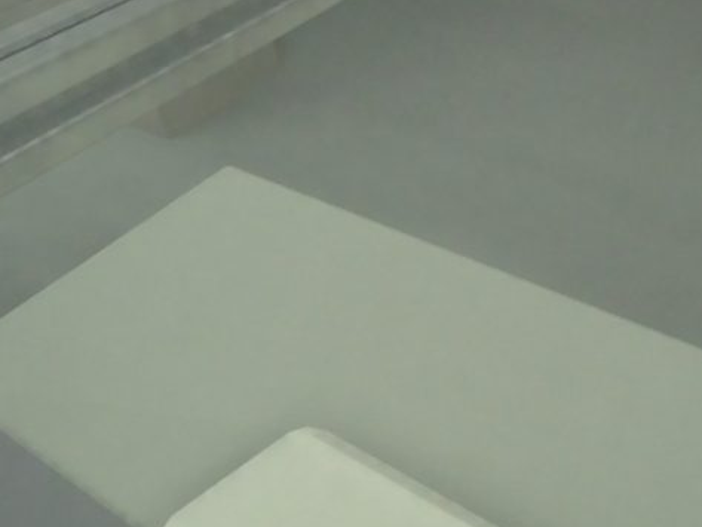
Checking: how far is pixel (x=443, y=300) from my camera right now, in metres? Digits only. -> 0.182
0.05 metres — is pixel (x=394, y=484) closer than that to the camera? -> Nope.
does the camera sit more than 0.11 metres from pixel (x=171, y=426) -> Yep.
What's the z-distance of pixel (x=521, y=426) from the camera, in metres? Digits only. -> 0.151
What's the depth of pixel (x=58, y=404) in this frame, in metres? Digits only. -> 0.173
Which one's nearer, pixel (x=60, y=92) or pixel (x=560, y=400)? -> pixel (x=560, y=400)
